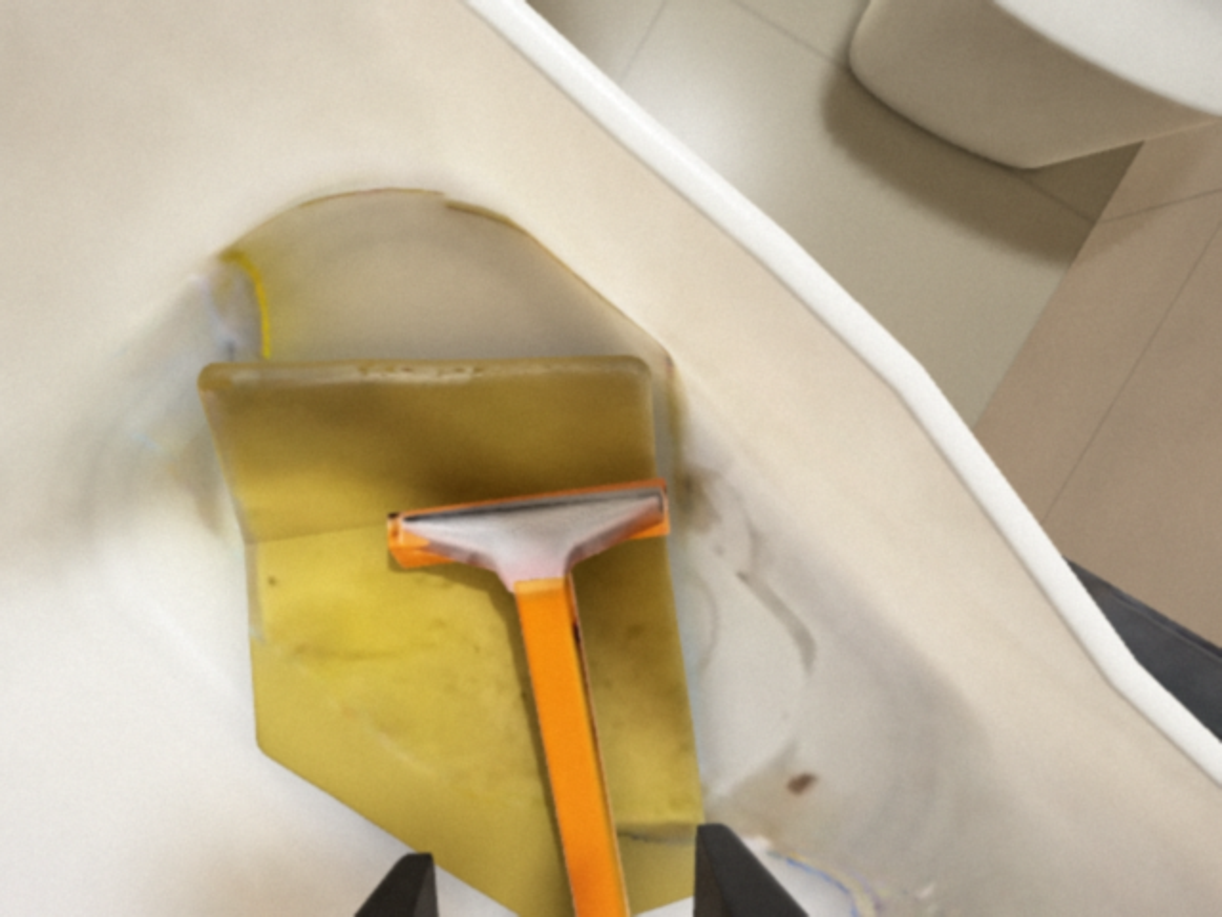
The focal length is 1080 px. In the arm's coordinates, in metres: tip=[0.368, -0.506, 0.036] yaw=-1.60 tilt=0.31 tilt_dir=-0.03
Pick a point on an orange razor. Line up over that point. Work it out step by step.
Orange razor: at (592, 803)
Going straight down, the gripper lands at: (562, 693)
Error right in the picture ≈ 0.005 m
Error up in the picture ≈ -0.021 m
Picture right, in the arm's axes = (cos(yaw), sin(yaw)) = (cos(-1.60), sin(-1.60)) = (-0.029, -1.000)
Picture up, in the arm's axes = (-sin(yaw), cos(yaw)) = (1.000, -0.029)
Move = error right × picture right + error up × picture up = 0.005 × (-0.029, -1.000) + (-0.021) × (1.000, -0.029) = (-0.021, -0.004) m
Target = tip + move = (0.368, -0.506) + (-0.021, -0.004) = (0.347, -0.510) m
Length of the move = √((-0.021)² + (-0.004)²) = 0.021 m
Already lined up (within 0.02 m)? 0.021 ≥ 0.02, so no
